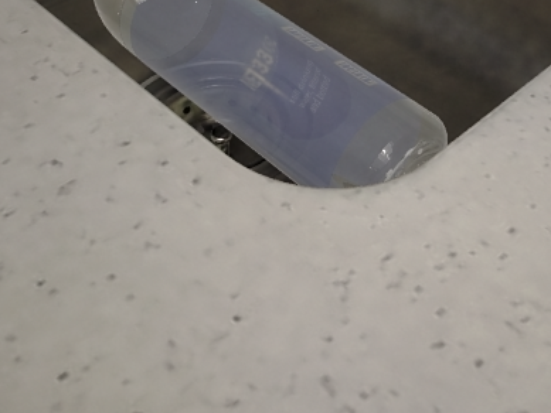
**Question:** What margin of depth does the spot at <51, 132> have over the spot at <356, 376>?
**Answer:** It's 5.4 centimetres farther away.

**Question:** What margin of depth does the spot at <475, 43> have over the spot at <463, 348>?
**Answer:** It's 29.9 centimetres farther away.

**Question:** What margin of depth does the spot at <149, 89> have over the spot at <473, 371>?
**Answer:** It's 29.9 centimetres farther away.

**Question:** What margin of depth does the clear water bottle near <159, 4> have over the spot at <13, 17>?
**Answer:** It's 15.6 centimetres farther away.

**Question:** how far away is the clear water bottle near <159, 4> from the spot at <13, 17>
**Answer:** My estimate is 16.5 centimetres.

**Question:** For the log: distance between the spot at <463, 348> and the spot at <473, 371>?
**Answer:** roughly 0.6 centimetres

